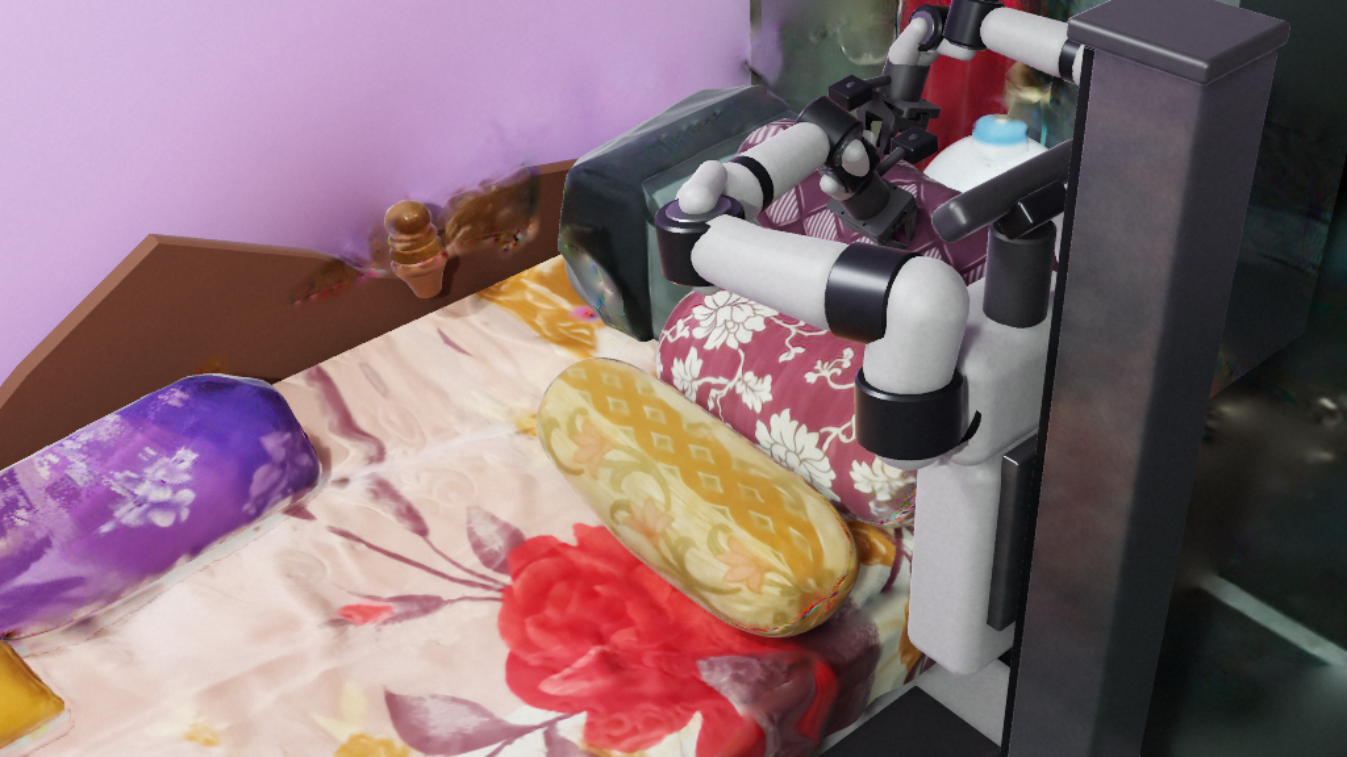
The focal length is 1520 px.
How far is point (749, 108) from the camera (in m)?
2.287
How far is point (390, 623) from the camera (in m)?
1.825
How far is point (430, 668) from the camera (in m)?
1.786
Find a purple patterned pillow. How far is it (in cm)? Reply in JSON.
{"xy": [211, 489], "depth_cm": 186.8}
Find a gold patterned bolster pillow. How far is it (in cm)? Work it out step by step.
Position in the image: (625, 454)
Opposite edges: (647, 564), (739, 432)
Span in pixels = sqrt((739 - 647)^2 + (564 - 432)^2) = 161 px
Physical span: about 20.2 cm
Depth = focal length * physical span / span in pixels = 1520 * 20.2 / 161 = 190.7 cm
